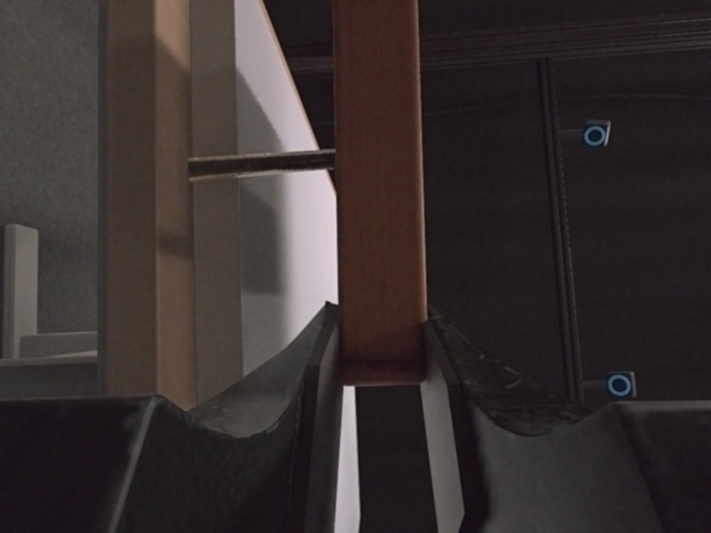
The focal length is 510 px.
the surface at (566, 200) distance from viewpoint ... 181 centimeters.
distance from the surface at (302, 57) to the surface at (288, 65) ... 5 centimeters.
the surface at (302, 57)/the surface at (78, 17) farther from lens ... The surface at (302, 57).
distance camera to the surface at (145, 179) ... 17 centimeters.
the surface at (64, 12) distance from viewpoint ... 109 centimeters.
